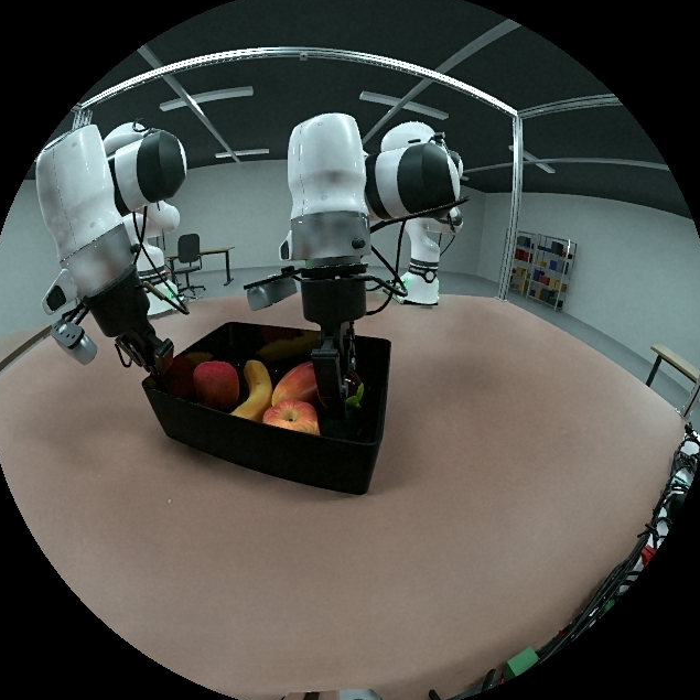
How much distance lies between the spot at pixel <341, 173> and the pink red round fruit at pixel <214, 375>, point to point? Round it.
Just about 32 centimeters.

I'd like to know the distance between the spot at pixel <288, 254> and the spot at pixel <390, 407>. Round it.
About 29 centimeters.

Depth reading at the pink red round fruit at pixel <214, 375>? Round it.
34 centimeters, roughly.

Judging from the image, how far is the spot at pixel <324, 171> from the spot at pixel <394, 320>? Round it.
Somewhere around 63 centimeters.

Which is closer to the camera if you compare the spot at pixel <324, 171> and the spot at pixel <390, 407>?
The spot at pixel <324, 171>, it seems.

